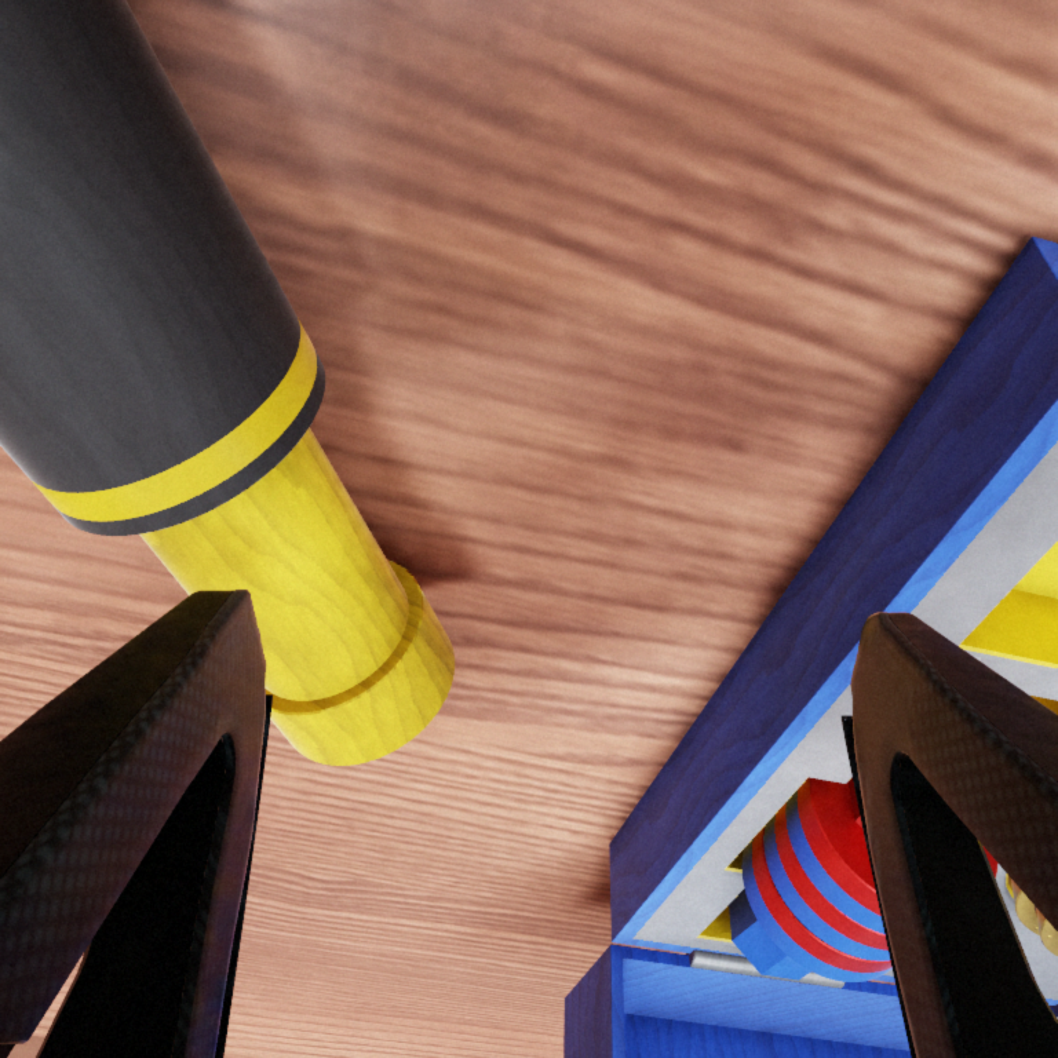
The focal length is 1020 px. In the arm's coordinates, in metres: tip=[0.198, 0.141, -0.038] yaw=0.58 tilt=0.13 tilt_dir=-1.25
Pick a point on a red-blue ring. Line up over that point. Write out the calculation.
Red-blue ring: pixel (780, 931)
Where the gripper would land: (567, 321)
Offset right in the picture ≈ 0.046 m
Offset up in the picture ≈ -0.114 m
Picture right, in the arm's axes = (cos(yaw), sin(yaw)) = (cos(0.58), sin(0.58)) = (0.836, 0.548)
Picture up, in the arm's axes = (-sin(yaw), cos(yaw)) = (-0.548, 0.836)
Move = offset right × picture right + offset up × picture up = 0.046 × (0.836, 0.548) + (-0.114) × (-0.548, 0.836) = (0.101, -0.070) m
Target = tip + move = (0.198, 0.141) + (0.101, -0.070) = (0.299, 0.071) m
Distance to move = √(0.101² + (-0.070)²) = 0.123 m
Already lined up (within 0.02 m)? 0.123 ≥ 0.02, so no
